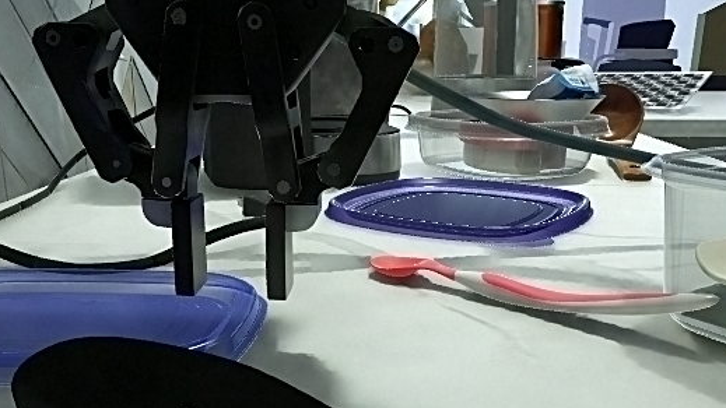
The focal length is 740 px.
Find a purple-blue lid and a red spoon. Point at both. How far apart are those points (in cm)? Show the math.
Purple-blue lid: pixel (535, 207), depth ≈ 53.0 cm
Red spoon: pixel (700, 301), depth ≈ 27.6 cm
Gap in the image plane ≈ 5.5 cm
Depth gap = 53.0 - 27.6 = 25.4 cm
Total distance = √(gap in the image plane² + depth gap²) = √(5.5² + 25.4²) = 26.0 cm
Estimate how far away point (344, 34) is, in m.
0.258
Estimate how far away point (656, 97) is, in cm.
141.0
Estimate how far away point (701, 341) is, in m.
0.292
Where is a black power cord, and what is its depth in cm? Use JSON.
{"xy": [34, 261], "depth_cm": 38.5}
